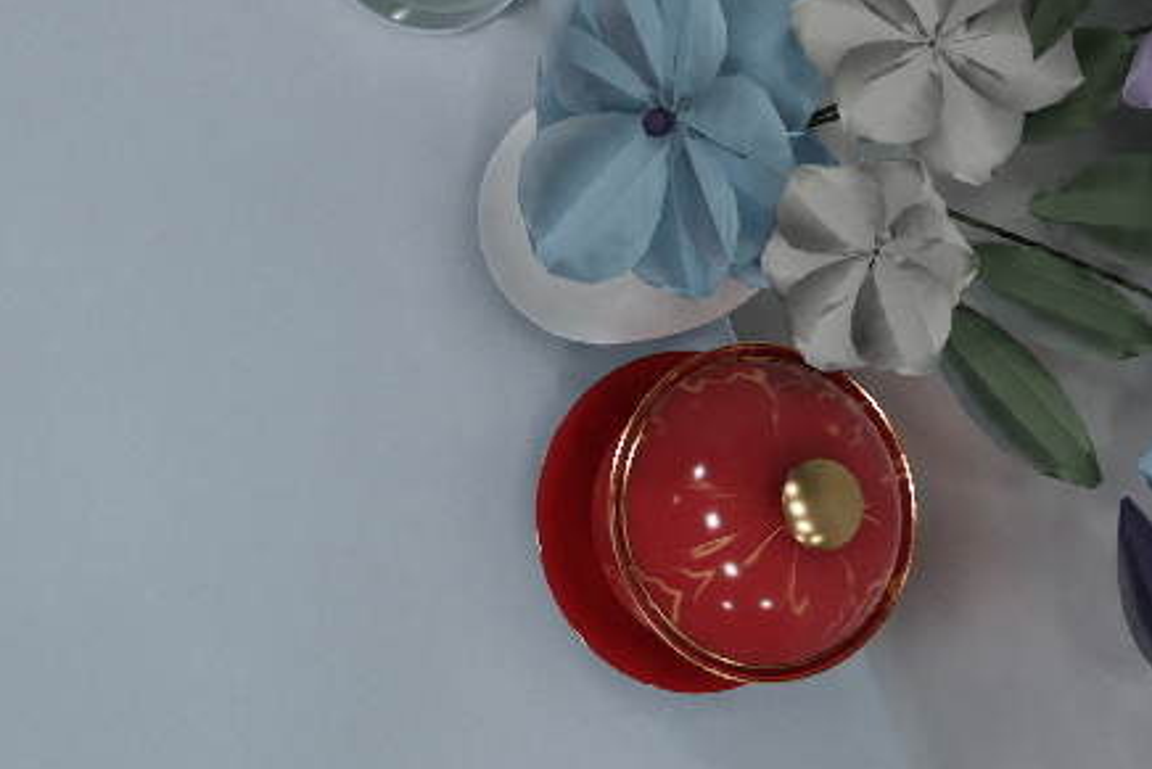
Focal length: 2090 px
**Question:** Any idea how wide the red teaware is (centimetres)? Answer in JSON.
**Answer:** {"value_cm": 9.3}

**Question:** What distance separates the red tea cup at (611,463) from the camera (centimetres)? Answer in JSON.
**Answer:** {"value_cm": 68.6}

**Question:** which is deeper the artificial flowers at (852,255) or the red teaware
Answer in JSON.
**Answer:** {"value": "red teaware"}

